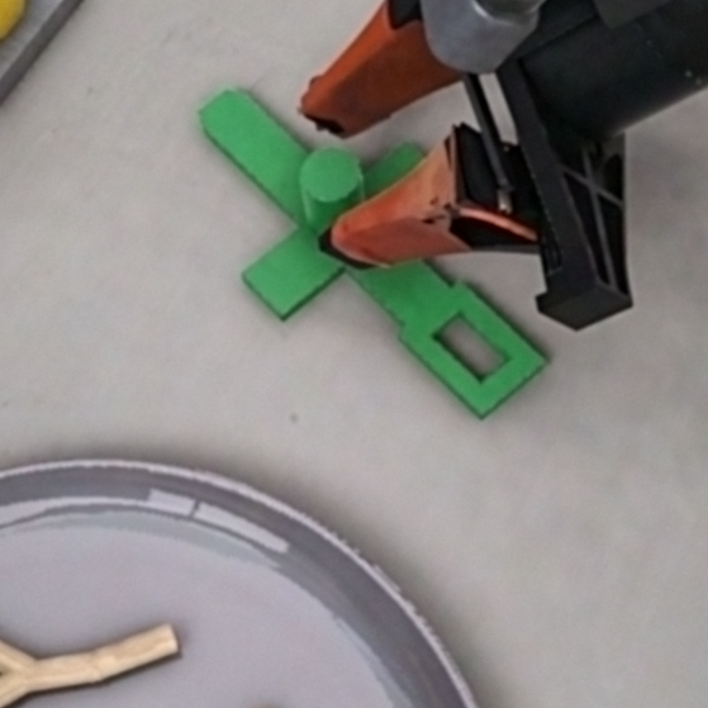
- How much distance separates the camera from the forked twig at <28, 675>?
Options: 492 mm | 807 mm
- 492 mm
- I need to know: is the point at <155, 152> over 790 mm from the camera?
Options: No | Yes
- No
- Say the depth of the point at <141, 309>.
Options: 555 mm | 130 mm | 269 mm | 63 mm
- 555 mm
